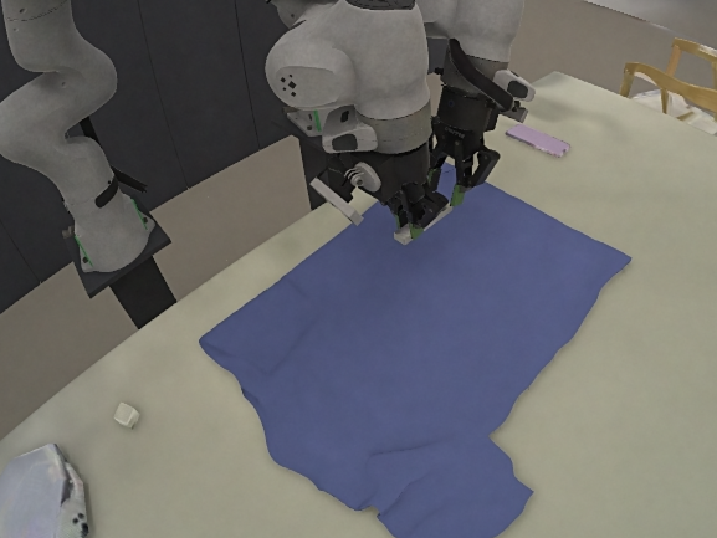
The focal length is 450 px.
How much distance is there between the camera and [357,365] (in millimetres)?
652

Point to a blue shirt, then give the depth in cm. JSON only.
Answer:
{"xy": [397, 396], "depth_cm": 60.7}

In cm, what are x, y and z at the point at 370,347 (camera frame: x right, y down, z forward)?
(1.7, 11.6, 67.2)

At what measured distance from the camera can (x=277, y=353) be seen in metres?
0.679

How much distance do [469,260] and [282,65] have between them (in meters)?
0.474

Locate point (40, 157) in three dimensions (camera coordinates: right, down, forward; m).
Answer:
(-0.539, -0.167, 0.617)

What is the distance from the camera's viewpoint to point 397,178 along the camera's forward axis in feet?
1.776

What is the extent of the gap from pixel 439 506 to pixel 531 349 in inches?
10.66

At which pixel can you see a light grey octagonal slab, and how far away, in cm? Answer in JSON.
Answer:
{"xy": [44, 518], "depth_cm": 46.5}

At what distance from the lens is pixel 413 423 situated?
1.900 ft

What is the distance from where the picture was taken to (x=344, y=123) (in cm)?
50.6

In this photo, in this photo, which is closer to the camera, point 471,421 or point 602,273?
point 471,421

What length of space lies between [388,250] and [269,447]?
15.68 inches

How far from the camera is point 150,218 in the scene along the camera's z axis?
3.056 ft

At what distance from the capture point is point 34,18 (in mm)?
458

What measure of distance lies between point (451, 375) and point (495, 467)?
150 mm

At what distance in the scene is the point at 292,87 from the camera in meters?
0.452

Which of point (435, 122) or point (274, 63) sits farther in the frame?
point (435, 122)
